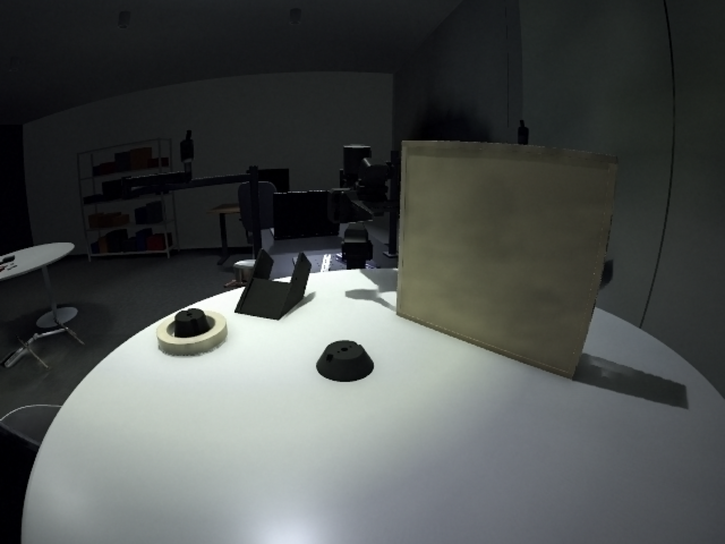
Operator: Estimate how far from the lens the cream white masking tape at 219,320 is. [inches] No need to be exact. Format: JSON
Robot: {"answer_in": 20}
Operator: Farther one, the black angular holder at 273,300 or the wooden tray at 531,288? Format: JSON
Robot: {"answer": "black angular holder"}
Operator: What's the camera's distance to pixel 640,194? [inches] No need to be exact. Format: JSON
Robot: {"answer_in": 32}
